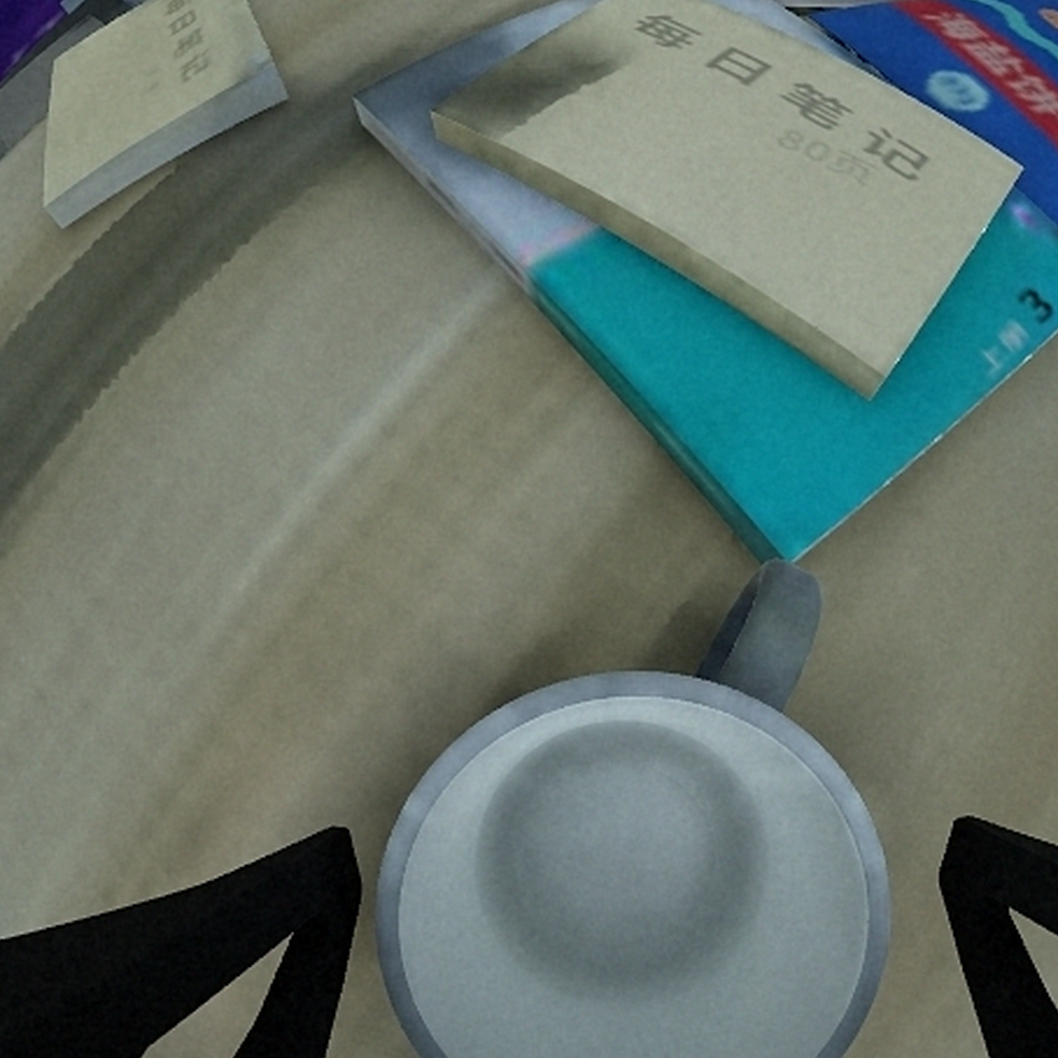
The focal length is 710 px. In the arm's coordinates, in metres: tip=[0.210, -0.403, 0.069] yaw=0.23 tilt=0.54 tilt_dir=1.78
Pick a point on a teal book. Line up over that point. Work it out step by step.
Teal book: pixel (791, 481)
Where the gripper would land: (637, 821)
Gap right in the picture: about 0.046 m
Gap up in the picture: about 0.094 m
Picture right, in the arm's axes = (cos(yaw), sin(yaw)) = (cos(0.23), sin(0.23)) = (0.974, 0.228)
Picture up, in the arm's axes = (-sin(yaw), cos(yaw)) = (-0.228, 0.974)
Move = gap right * picture right + gap up * picture up = 0.046 * (0.974, 0.228) + 0.094 * (-0.228, 0.974) = (0.023, 0.102) m
New position = tip + move = (0.210, -0.403) + (0.023, 0.102) = (0.233, -0.301) m
Distance to move = sqrt(0.023^2 + 0.102^2) = 0.105 m
Already lined up (within 0.02 m)? 0.105 >= 0.02, so no
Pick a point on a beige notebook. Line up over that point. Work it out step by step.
Beige notebook: pixel (625, 117)
Where the gripper would land: (637, 821)
Gap right in the picture: about -0.001 m
Gap up in the picture: about 0.231 m
Picture right, in the arm's axes = (cos(yaw), sin(yaw)) = (cos(0.23), sin(0.23)) = (0.974, 0.228)
Picture up, in the arm's axes = (-sin(yaw), cos(yaw)) = (-0.228, 0.974)
Move = gap right * picture right + gap up * picture up = -0.001 * (0.974, 0.228) + 0.231 * (-0.228, 0.974) = (-0.054, 0.225) m
New position = tip + move = (0.210, -0.403) + (-0.054, 0.225) = (0.156, -0.178) m
Distance to move = sqrt((-0.054)^2 + 0.225^2) = 0.231 m
Already lined up (within 0.02 m)? 0.231 >= 0.02, so no
